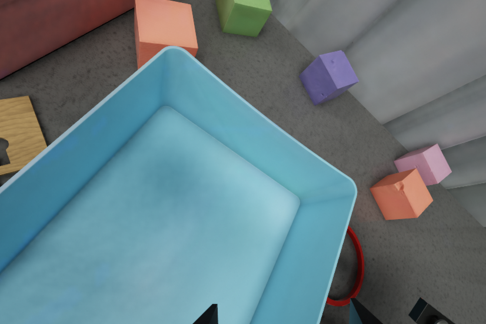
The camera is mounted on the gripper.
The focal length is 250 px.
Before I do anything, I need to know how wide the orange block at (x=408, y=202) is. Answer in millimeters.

83

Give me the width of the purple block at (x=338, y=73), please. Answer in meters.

0.084

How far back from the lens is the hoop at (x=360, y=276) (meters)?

0.370

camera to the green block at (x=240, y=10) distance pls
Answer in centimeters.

36.5

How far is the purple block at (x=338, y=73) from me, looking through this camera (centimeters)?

40.8

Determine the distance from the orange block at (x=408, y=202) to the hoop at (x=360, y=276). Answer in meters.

0.134

